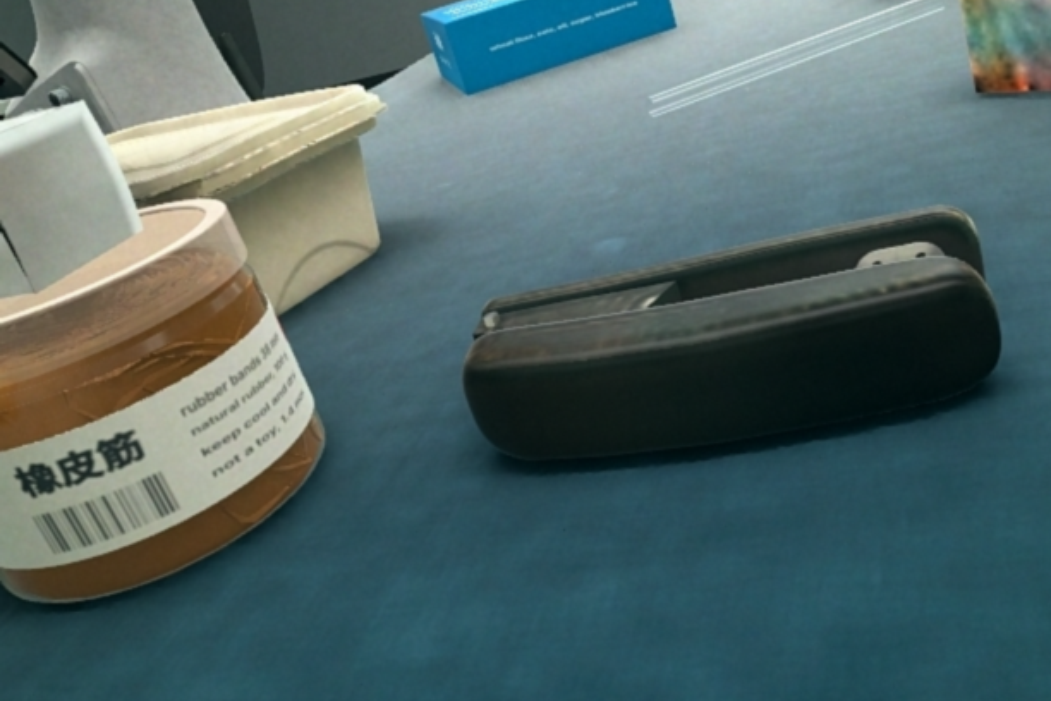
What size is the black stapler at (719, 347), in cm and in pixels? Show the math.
Actual size ≈ 11.4 cm
Edges: (467, 400), (990, 291)
Size in the image = √((990 - 467)² + (400 - 291)²) = 534 px
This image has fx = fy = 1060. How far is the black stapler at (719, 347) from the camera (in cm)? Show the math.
Depth = focal length · actual size / size in the image = 1060 · 11.4 / 534 = 22.6 cm
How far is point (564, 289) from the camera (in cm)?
25.8
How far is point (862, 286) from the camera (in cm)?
21.5
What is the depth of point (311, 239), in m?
0.40
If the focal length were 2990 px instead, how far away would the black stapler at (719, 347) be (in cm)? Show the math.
Depth = focal length · actual size / size in the image = 2990 · 11.4 / 534 = 63.8 cm
